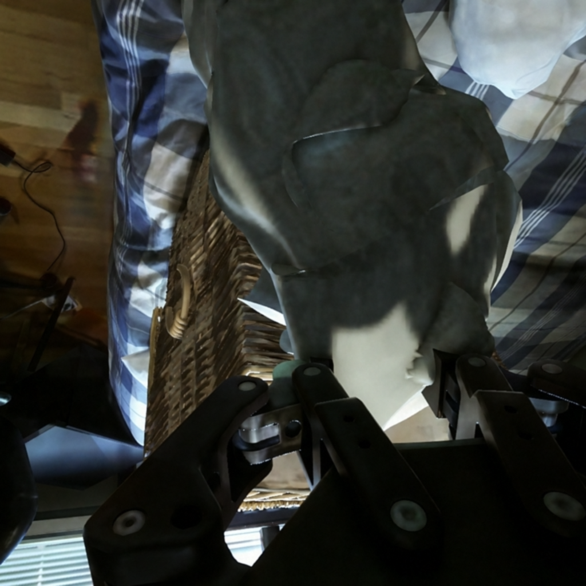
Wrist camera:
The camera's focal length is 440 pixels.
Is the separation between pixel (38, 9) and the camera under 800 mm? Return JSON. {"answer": false}
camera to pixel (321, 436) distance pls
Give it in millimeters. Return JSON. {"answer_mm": 98}
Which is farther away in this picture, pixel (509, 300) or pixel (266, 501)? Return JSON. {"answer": "pixel (509, 300)"}
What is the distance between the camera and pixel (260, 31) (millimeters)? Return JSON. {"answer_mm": 145}
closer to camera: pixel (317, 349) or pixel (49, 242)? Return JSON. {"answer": "pixel (317, 349)"}
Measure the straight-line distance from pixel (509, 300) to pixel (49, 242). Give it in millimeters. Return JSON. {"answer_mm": 1565}
